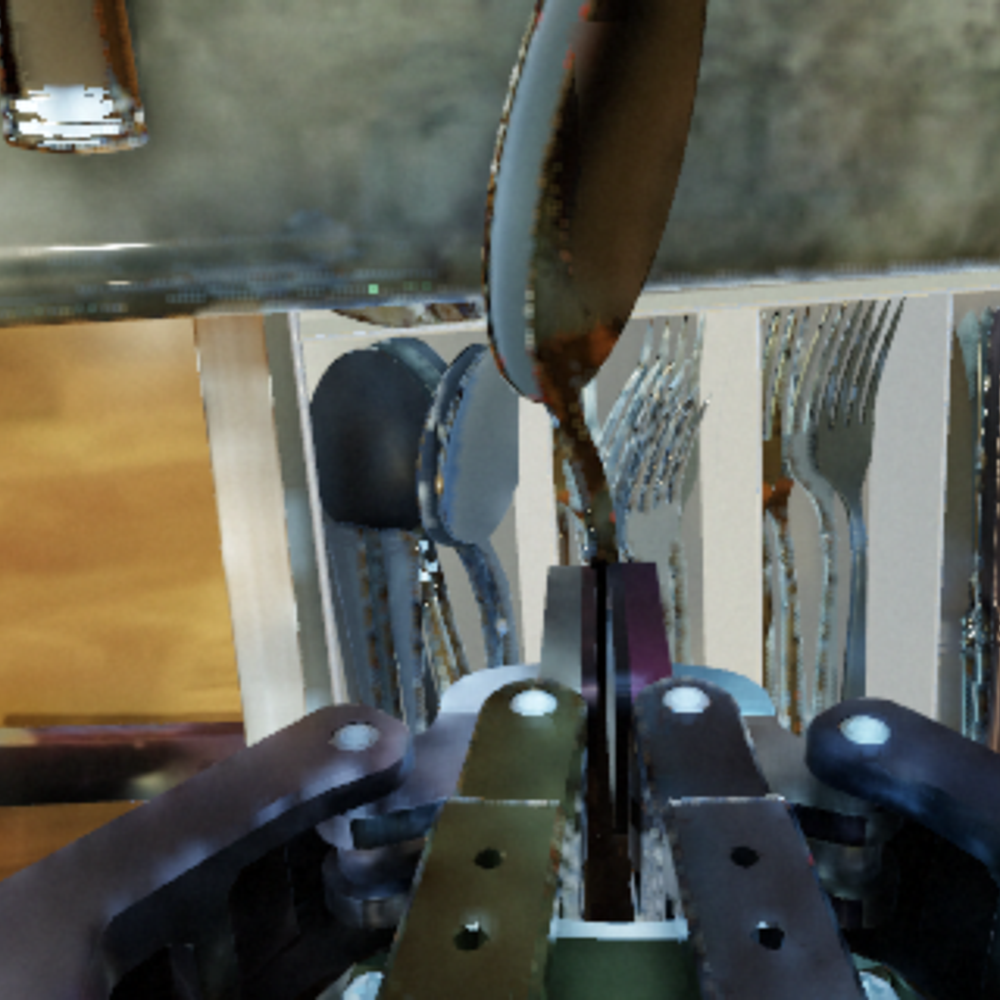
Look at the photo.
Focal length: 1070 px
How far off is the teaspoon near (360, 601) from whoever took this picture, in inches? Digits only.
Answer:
13.4
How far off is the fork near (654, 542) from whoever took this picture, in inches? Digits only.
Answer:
14.8
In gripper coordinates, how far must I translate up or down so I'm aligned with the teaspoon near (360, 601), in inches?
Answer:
3.0 down
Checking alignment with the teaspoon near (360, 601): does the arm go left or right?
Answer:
left
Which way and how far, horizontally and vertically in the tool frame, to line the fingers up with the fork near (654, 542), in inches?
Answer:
0.9 to the right; 2.8 down
